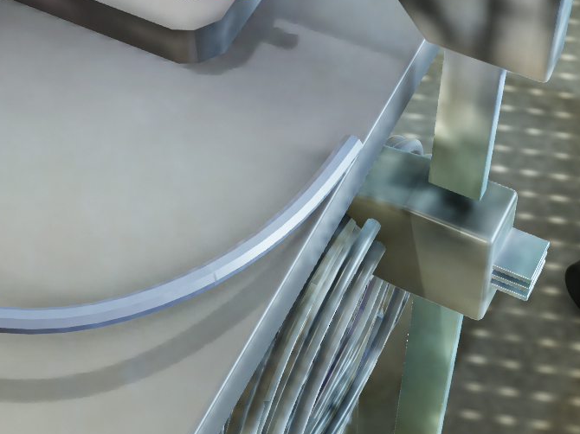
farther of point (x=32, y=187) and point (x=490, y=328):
Point (x=490, y=328)
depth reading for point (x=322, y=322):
0.378 m
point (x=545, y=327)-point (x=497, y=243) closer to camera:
Point (x=497, y=243)
